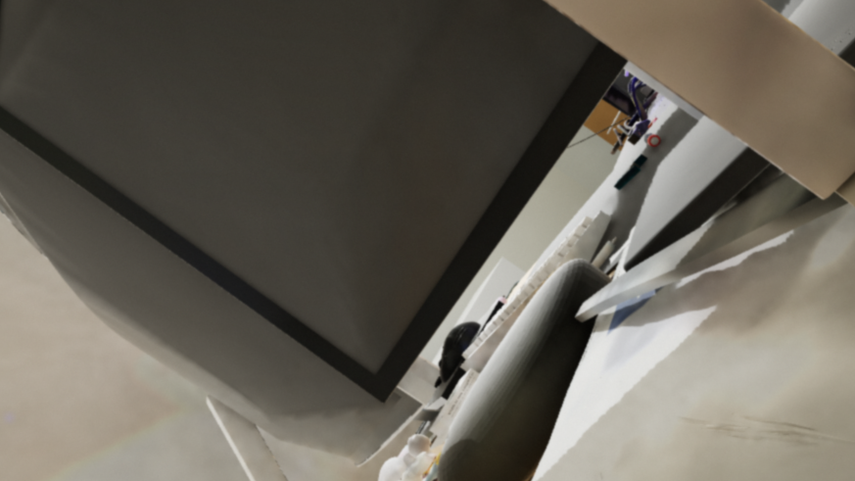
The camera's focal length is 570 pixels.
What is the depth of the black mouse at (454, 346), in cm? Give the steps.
True size ≈ 11.2 cm
Opposite edges: (439, 370), (471, 321)
Size in pixels = √((471 − 439)² + (370 − 321)²) = 59 px
Depth = focal length × true size / size in pixels = 570 × 11.2 / 59 = 108.2 cm
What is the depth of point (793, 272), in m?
0.189
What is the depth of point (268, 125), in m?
0.264
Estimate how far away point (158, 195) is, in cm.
32.7
